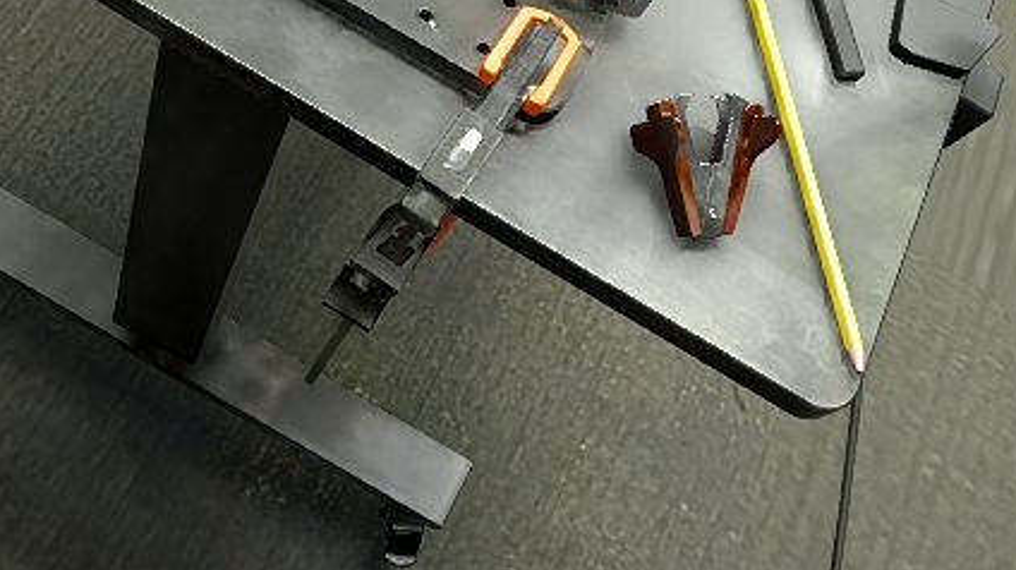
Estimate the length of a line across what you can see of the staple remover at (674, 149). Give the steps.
True size ≈ 5.0 cm
Edges: (630, 128), (747, 183)
Size in pixels = sqrt((747 - 630)^2 + (183 - 128)^2) = 129 px
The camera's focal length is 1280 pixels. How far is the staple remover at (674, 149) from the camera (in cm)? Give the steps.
Depth = focal length * true size / size in pixels = 1280 * 5.0 / 129 = 49.6 cm
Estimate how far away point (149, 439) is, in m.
1.164
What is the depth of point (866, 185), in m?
0.533
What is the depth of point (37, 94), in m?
1.260
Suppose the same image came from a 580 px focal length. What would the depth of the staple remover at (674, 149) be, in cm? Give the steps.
Depth = focal length * true size / size in pixels = 580 * 5.0 / 129 = 22.5 cm
